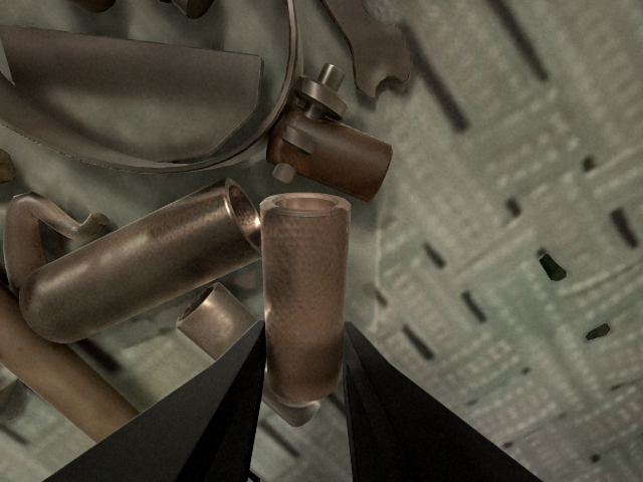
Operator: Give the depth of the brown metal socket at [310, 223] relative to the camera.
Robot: The brown metal socket at [310, 223] sits about 8.1 centimeters away.
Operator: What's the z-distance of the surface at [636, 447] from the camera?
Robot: Maybe 19.6 centimeters.
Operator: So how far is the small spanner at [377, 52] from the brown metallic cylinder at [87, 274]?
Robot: 14.7 centimeters or so.
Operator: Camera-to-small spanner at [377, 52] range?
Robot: Its depth is about 12.0 centimeters.
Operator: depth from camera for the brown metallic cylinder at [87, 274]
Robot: I'd estimate 12.2 centimeters.
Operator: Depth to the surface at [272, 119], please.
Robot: 10.3 centimeters, roughly.
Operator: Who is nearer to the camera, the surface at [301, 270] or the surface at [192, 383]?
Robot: The surface at [192, 383] is the nearer one.
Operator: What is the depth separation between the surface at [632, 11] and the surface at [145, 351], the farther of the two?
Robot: Close to 5.4 centimeters.
